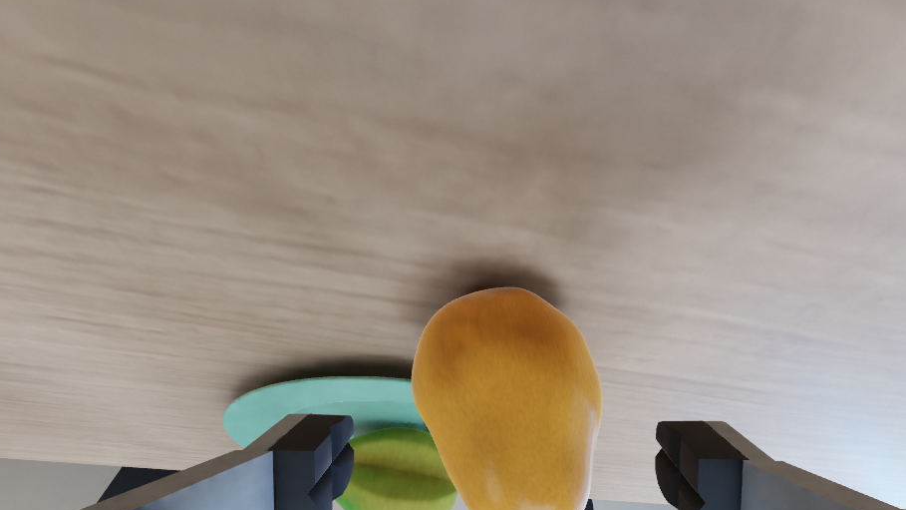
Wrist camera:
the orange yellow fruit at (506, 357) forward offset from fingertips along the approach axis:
0.6 in.
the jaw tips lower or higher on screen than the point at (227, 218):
Lower.
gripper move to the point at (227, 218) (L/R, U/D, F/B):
Left by 3.8 in, up by 2.3 in and forward by 1.3 in.
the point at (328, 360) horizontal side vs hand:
Left.
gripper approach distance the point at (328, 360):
4.0 in.
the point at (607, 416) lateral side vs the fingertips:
Right.
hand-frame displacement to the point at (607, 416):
Right by 3.0 in, down by 2.9 in and forward by 6.0 in.
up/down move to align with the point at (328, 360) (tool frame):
Down by 0.6 in.
